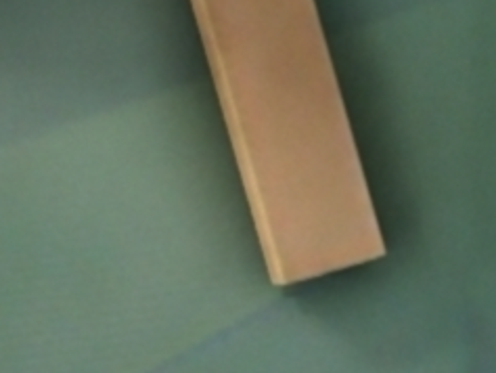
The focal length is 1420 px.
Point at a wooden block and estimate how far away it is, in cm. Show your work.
Location: (285, 120)
Opposite edges: (226, 125), (340, 92)
Span in pixels = sqrt((340 - 226)**2 + (125 - 92)**2) = 119 px
Physical span ~ 2.7 cm
Depth = focal length * physical span / span in pixels = 1420 * 2.7 / 119 = 32.2 cm
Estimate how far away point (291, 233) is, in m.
0.32
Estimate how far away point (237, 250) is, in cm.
32.8
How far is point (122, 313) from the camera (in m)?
0.32
